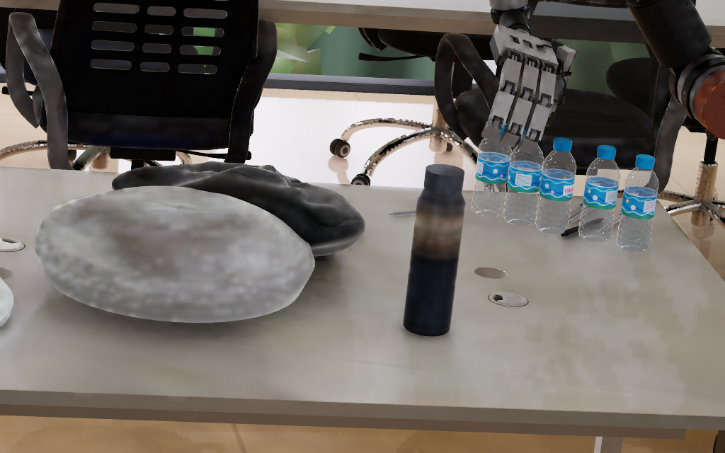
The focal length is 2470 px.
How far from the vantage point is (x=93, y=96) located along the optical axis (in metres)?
5.486

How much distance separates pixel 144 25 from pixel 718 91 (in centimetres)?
148.5

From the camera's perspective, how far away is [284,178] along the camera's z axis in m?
3.909

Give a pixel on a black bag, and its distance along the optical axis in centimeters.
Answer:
(344, 226), 376.6 centimeters

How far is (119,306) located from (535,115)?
2.955ft

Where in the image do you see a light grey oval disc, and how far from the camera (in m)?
(239, 242), 3.619 m

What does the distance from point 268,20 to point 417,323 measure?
7.027ft

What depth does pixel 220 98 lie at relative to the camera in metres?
5.545

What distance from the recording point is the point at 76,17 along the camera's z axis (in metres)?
5.391

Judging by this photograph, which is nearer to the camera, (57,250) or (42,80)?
(57,250)

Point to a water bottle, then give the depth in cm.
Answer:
(632, 231), 416.4 cm

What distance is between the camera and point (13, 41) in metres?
5.706

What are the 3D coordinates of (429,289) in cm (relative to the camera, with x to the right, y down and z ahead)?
(9.9, 9.3, 367.7)

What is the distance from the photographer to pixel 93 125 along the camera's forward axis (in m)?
5.455

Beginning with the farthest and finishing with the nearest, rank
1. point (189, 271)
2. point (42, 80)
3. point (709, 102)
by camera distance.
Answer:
point (42, 80), point (709, 102), point (189, 271)

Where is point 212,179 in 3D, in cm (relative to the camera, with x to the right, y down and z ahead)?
(-23.4, -7.3, 384.7)

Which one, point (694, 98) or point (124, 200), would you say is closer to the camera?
point (124, 200)

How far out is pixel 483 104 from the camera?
6042 millimetres

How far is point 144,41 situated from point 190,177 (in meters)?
1.558

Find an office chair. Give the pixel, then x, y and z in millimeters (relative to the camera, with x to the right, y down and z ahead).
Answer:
(190,52), at (-380, -387, 5480)

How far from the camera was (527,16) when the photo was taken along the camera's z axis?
440.0 centimetres
